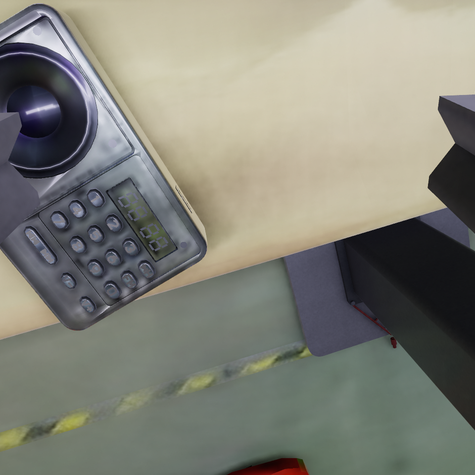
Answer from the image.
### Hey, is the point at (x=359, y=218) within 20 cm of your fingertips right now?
Yes

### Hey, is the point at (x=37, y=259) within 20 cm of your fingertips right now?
Yes

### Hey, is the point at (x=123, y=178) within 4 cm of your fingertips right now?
No

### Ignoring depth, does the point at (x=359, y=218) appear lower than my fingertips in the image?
Yes

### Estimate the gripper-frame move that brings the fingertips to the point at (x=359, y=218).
Right 6.0 cm, down 6.7 cm, forward 10.4 cm

